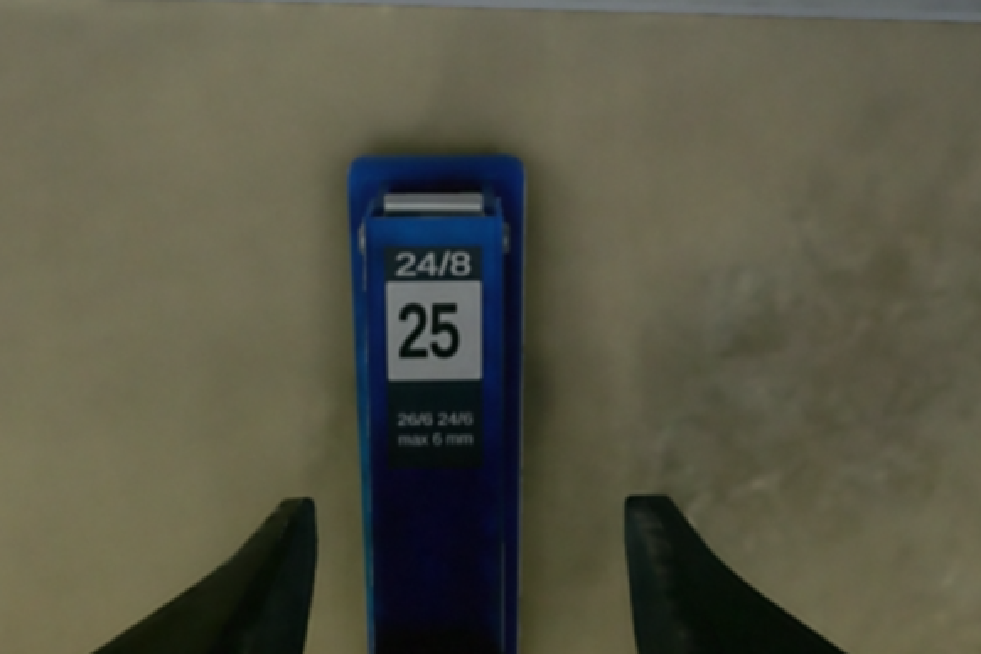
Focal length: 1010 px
The arm's lateral step to align the jaws with point (769,83) is 5.9 cm to the right.
To center point (944,423) on the tool axis, the gripper moves 10.6 cm to the right and 1.1 cm up.
The gripper's remaining advance to be level with point (769,83) is 3.0 cm.
